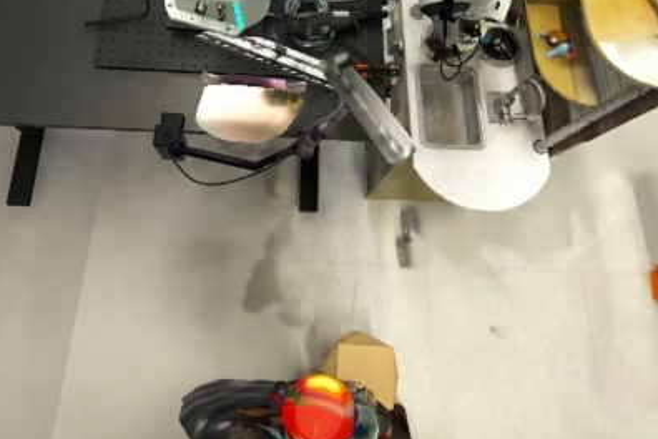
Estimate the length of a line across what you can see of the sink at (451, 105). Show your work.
Physical span ≈ 18.8 cm
Opposite edges: (417, 109), (481, 103)
Span in pixels = √((481 - 417)² + (109 - 103)²) = 64 px
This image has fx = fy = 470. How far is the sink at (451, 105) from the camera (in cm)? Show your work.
Depth = focal length · physical span / span in pixels = 470 · 18.8 / 64 = 138.1 cm
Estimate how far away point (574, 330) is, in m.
1.720
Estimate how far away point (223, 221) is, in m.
1.690
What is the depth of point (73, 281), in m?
1.573
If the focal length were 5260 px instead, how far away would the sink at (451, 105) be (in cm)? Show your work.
Depth = focal length · physical span / span in pixels = 5260 · 18.8 / 64 = 1545.1 cm
